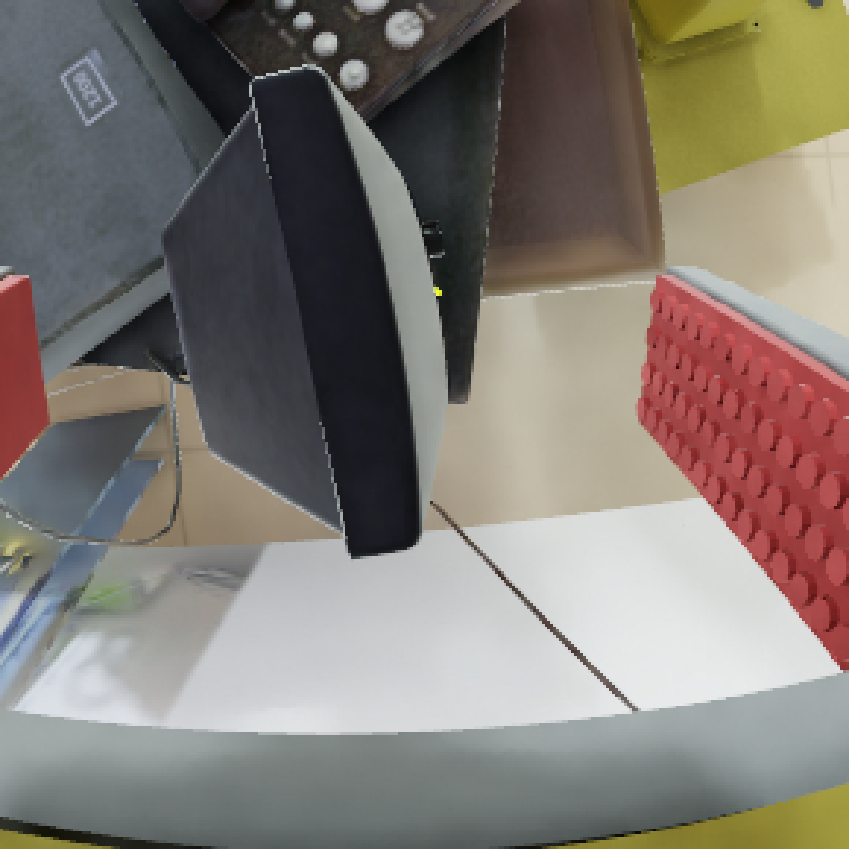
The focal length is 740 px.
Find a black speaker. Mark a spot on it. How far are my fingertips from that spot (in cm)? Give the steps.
Where the fingertips would meet: pixel (339, 323), depth ≈ 10.7 cm
Black speaker: pixel (361, 314), depth ≈ 12.6 cm
Forward = object depth - fingertip depth = 12.6 - 10.7 = 1.9 cm
Right of the fingertips ≈ 0.3 cm
Down from the fingertips ≈ -0.2 cm
Straight-line distance = √(forward² + right² + down²) = √(1.9² + 0.3² + (-0.2)²) = 1.9 cm
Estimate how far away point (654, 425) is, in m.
0.092
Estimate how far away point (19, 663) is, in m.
0.721
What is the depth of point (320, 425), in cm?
13.4
